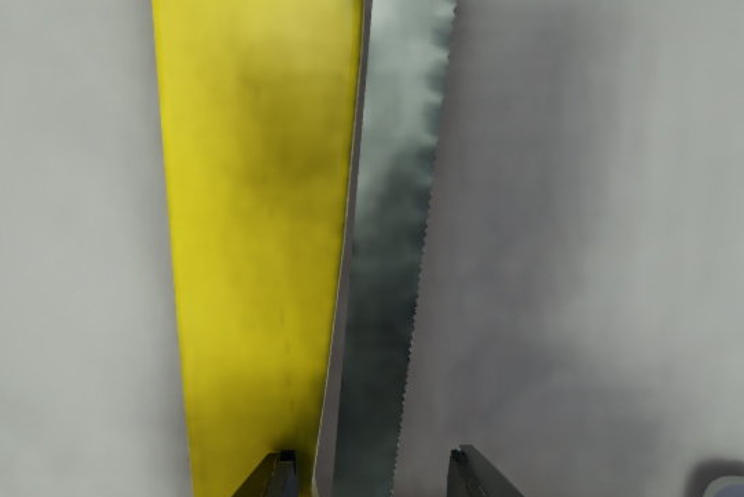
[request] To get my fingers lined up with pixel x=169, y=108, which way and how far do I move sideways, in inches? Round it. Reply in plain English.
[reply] With respect to the gripper tips, the lateral displacement of pixel x=169, y=108 is 1 in left.
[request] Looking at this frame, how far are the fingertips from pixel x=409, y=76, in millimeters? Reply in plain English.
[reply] Pixel x=409, y=76 lies roughly 70 mm from the fingertips.
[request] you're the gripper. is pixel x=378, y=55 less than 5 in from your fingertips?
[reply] Yes
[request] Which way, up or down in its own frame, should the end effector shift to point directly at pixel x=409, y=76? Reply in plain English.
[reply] In the gripper's own frame, the vertical direction toward pixel x=409, y=76 is up.
